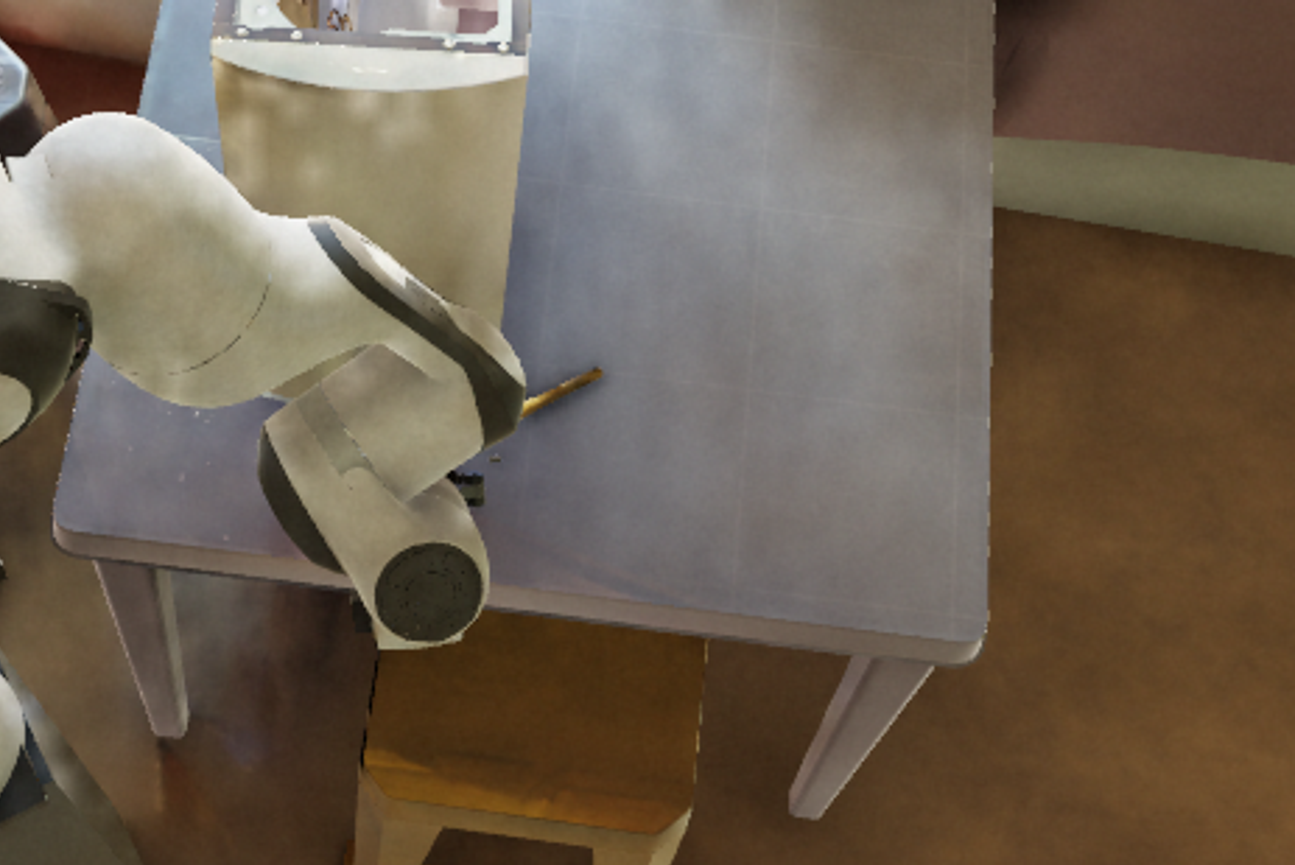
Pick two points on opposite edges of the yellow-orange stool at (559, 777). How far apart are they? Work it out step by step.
True size ≈ 30.3 cm
Endpoints: (361, 749), (693, 796)
Size in the image = sqrt((693 - 361)^2 + (796 - 749)^2) = 335 px
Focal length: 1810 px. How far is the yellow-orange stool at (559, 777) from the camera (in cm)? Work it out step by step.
Depth = focal length * true size / size in the image = 1810 * 30.3 / 335 = 163.7 cm
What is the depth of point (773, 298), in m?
1.552
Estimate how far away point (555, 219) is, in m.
1.572
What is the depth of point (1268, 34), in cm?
189.4
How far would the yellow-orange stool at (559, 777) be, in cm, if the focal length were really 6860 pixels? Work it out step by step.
Depth = focal length * true size / size in the image = 6860 * 30.3 / 335 = 620.5 cm
